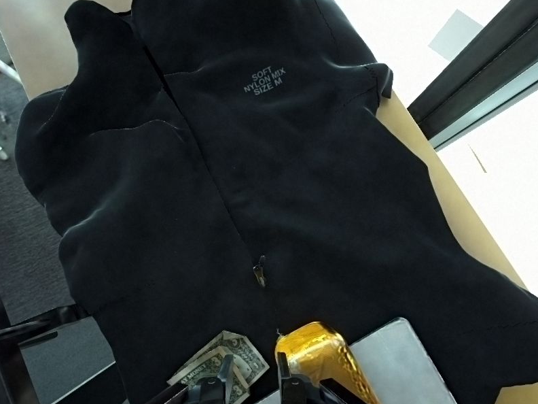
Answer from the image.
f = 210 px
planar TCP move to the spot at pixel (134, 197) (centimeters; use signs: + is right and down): -14.0, -15.3
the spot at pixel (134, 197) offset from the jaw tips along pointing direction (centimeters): 6.5
